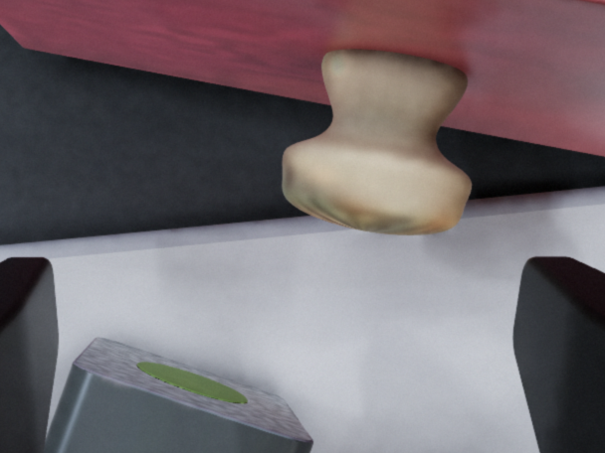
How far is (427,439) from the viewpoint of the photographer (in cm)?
17.9

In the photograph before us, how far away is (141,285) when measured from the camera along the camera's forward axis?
0.568 ft

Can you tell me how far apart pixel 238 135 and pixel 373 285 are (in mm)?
37

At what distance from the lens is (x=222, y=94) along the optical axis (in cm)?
18.1

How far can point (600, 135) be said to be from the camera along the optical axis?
155mm

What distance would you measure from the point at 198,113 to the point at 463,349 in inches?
2.53

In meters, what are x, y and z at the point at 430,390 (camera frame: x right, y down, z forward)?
(0.023, 0.030, 0.179)

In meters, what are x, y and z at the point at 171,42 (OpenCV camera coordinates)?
(-0.018, -0.026, 0.137)

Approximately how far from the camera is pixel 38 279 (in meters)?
0.087

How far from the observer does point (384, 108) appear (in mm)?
120

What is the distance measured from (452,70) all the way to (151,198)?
7.5cm

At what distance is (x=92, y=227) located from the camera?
0.583 feet

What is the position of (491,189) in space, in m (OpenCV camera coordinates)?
(0.035, -0.007, 0.186)

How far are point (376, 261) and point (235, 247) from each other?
2.5 cm

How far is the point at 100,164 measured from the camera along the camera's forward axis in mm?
178

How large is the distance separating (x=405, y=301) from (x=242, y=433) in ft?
0.175

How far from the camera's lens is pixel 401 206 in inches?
4.57
